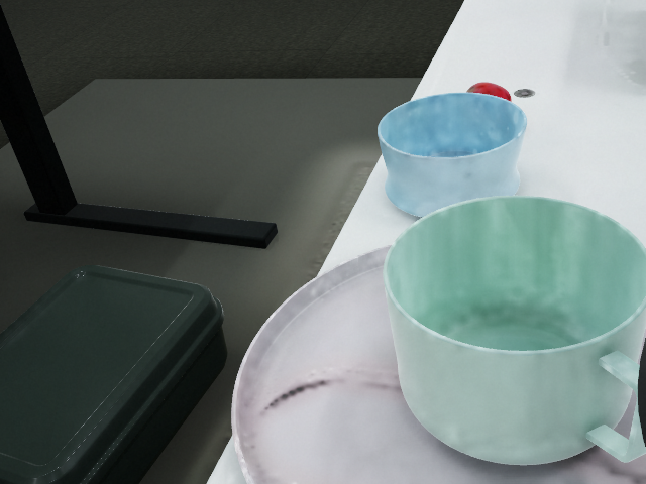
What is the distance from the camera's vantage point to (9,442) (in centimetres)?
100.8

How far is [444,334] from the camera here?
434 mm

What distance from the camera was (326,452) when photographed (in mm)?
382

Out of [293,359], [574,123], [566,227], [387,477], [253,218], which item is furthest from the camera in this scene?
[253,218]

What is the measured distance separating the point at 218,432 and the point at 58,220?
858 mm

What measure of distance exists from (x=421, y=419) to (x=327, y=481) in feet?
0.187

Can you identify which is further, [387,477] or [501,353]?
[387,477]

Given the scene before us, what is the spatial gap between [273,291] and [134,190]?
0.633 meters

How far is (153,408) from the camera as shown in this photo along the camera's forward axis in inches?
42.74

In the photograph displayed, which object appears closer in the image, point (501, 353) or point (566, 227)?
point (501, 353)

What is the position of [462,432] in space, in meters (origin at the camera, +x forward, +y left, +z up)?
(0.346, -0.067, -0.091)

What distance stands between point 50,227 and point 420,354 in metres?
1.629

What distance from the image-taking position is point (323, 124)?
6.766 ft

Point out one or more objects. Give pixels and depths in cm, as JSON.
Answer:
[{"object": "green mug", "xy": [566, 331], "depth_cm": 42.2}, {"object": "blue bowl", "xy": [469, 129], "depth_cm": 60.9}]

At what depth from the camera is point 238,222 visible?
5.371ft

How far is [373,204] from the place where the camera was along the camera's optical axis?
58.5cm

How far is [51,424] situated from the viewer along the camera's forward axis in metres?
1.026

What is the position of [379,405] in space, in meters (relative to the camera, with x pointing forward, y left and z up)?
(0.403, -0.031, -0.091)
